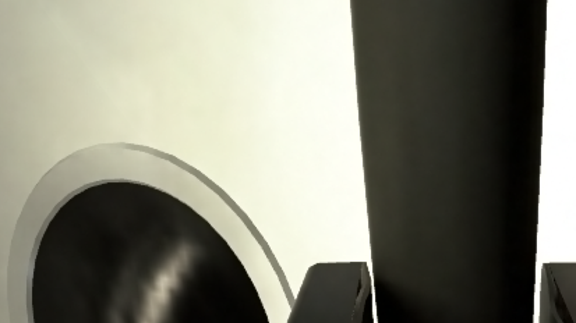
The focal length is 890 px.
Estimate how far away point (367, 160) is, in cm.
9.6
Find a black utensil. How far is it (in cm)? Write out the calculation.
Location: (435, 202)
Edges: (368, 224), (537, 224)
Size in the image = 537 - 368 = 169 px
Real size ≈ 1.9 cm
Depth = focal length · real size / size in the image = 890 · 1.9 / 169 = 10.0 cm
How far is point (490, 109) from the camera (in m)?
0.09
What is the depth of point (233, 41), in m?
0.19
